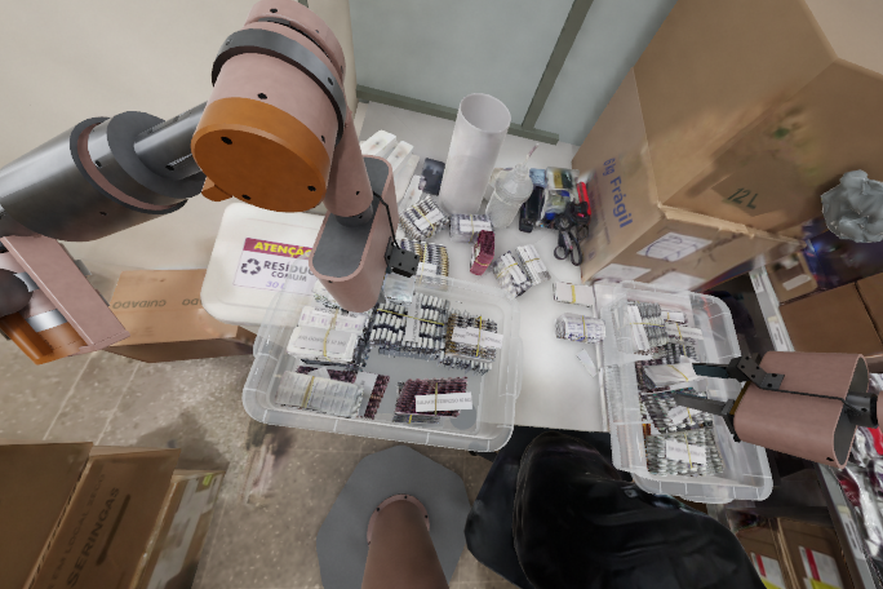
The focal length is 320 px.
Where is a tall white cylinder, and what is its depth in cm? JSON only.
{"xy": [480, 120], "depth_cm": 59.8}
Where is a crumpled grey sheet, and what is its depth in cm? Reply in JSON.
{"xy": [856, 211], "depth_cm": 43.7}
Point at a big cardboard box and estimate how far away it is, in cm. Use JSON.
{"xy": [661, 249], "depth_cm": 59.4}
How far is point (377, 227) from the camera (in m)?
0.307
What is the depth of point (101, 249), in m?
1.130
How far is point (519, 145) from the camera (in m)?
0.858
